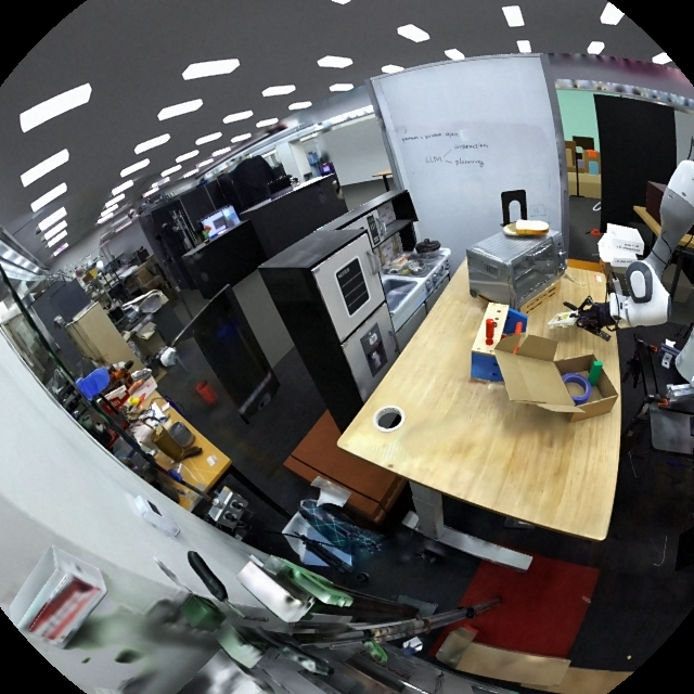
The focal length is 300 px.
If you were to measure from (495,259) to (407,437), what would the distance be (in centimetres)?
64.0

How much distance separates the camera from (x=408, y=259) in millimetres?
1530

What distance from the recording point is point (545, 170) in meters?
1.239

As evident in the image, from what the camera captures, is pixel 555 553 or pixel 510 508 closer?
pixel 510 508

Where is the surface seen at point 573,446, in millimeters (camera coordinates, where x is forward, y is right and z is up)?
(576, 572, -251)

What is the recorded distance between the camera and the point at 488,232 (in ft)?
5.499

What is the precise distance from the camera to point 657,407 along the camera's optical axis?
58.6cm

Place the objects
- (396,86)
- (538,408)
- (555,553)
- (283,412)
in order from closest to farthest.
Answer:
(538,408) < (555,553) < (396,86) < (283,412)

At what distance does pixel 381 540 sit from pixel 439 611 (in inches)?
18.66

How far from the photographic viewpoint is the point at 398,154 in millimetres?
1574

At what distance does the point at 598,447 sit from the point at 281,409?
6.648ft

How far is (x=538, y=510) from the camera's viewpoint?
1.645 feet

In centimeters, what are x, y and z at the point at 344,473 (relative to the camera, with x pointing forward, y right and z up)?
(144.3, -1.4, -64.9)

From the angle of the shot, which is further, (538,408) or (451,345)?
(451,345)

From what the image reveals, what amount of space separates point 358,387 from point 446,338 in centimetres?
38.3

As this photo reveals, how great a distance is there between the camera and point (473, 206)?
1609 mm

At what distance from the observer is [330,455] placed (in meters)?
1.552
